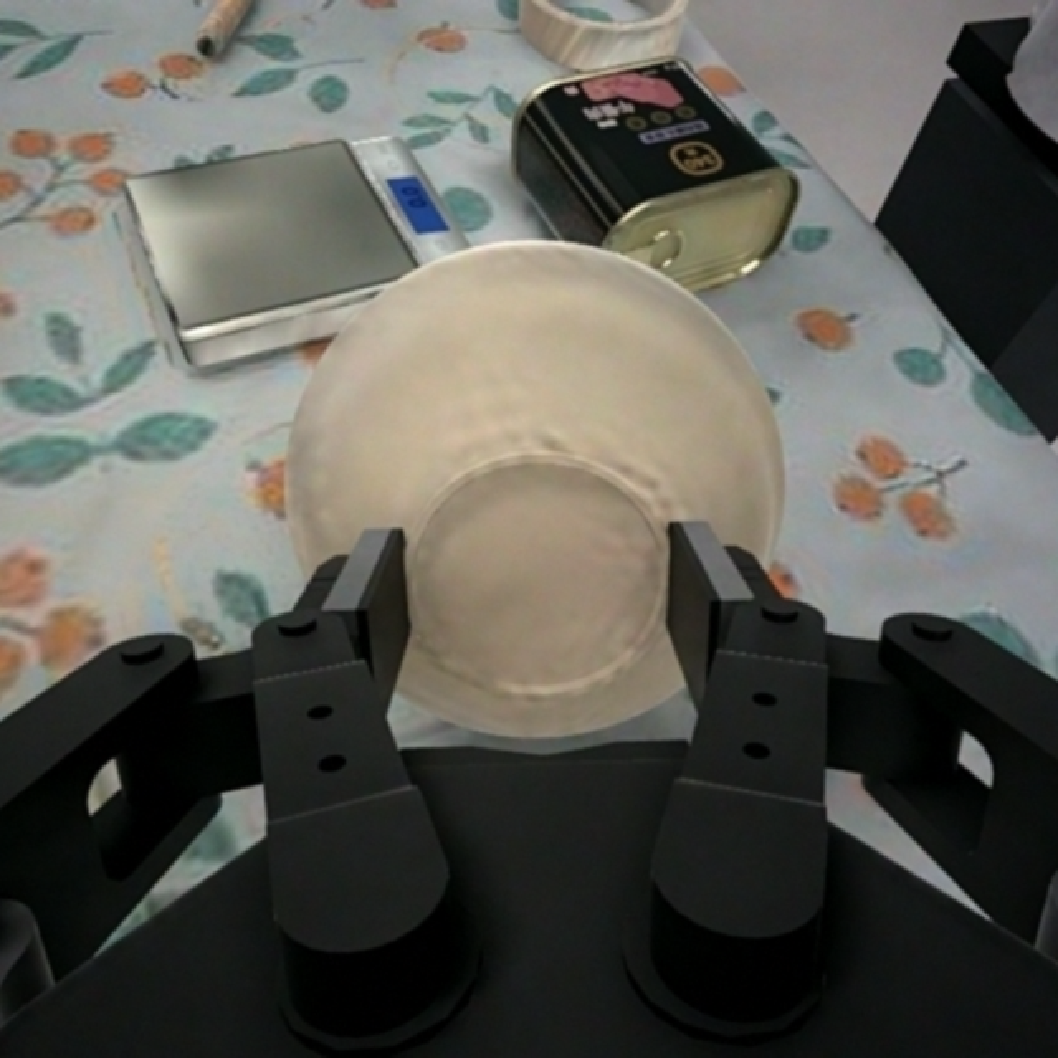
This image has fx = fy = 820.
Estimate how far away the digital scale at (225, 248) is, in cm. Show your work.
Real size ≈ 12.5 cm
Edges: (153, 274), (442, 202)
Size in the image = √((442 - 153)² + (274 - 202)²) = 298 px
Depth = focal length × real size / size in the image = 820 × 12.5 / 298 = 34.4 cm
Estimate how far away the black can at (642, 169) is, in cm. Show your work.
Real size ≈ 11.9 cm
Edges: (552, 77), (745, 276)
Size in the image = √((745 - 552)² + (276 - 77)²) = 277 px
Depth = focal length × real size / size in the image = 820 × 11.9 / 277 = 35.2 cm
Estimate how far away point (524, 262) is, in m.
0.170
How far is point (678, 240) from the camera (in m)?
0.341
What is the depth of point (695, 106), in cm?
34.7
